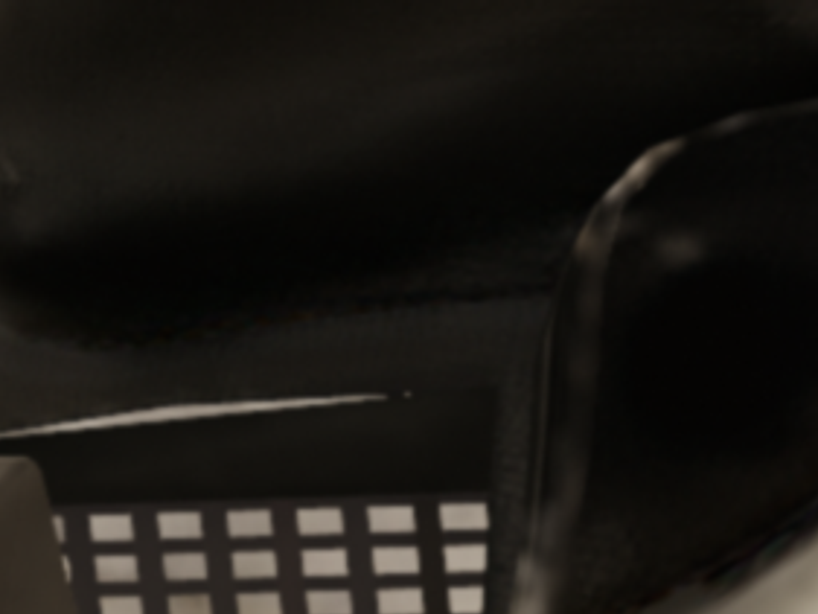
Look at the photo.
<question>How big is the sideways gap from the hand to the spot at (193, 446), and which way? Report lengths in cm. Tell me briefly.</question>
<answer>Should be 4.1 centimeters to the left.</answer>
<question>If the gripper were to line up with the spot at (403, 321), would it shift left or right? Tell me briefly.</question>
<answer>From what I can see, left.</answer>
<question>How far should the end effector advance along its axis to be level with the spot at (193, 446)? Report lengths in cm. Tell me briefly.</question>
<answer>About 6.3 centimeters.</answer>
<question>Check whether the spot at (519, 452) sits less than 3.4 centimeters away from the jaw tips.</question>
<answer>No.</answer>
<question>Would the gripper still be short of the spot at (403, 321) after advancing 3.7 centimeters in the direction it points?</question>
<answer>Yes.</answer>
